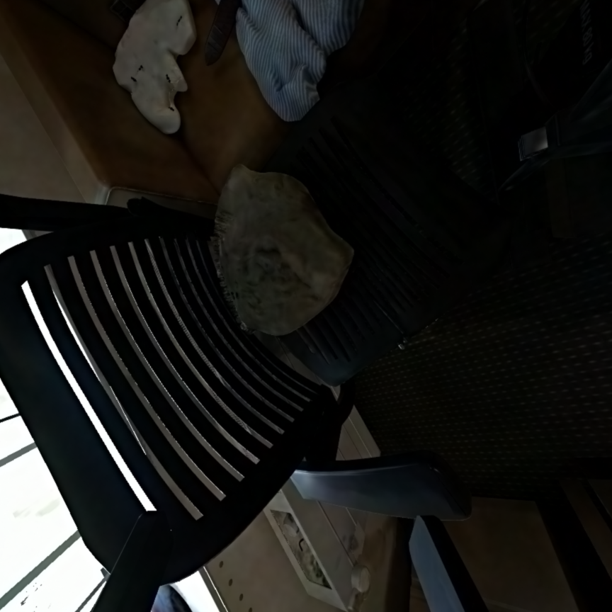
camera depth of the point at (112, 472) ... 249 millimetres
extra camera distance the striped cloth at (277, 27) compared to the point at (583, 110) ... 213 millimetres
camera-to-point at (380, 93) distance ... 338 millimetres
further back: the point at (236, 225) or the point at (602, 92) ... the point at (236, 225)
estimated depth of the black chair at (444, 207) ... 343 millimetres
sensor-to-point at (122, 343) distance ... 310 millimetres
the black chair at (444, 207) ↔ the point at (380, 93) distance ... 202 millimetres
